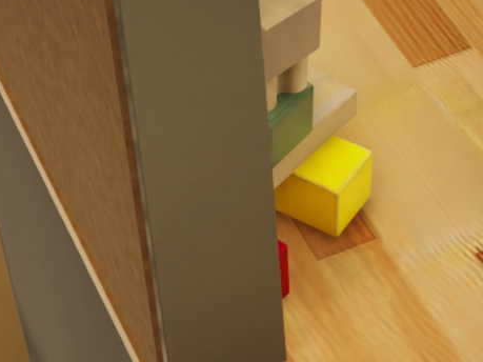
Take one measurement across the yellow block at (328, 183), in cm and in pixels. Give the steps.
Physical span ≈ 4.1 cm
Edge pixels: (299, 220), (359, 146)
Span in pixels = sqrt((359 - 299)^2 + (220 - 146)^2) = 95 px
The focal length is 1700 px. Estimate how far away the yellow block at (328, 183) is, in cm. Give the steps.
Distance = focal length * physical span / span in pixels = 1700 * 4.1 / 95 = 73.4 cm
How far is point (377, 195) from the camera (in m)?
0.730
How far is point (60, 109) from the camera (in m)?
0.670
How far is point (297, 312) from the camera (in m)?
0.692
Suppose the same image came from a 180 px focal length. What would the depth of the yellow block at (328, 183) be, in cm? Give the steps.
Distance = focal length * physical span / span in pixels = 180 * 4.1 / 95 = 7.8 cm
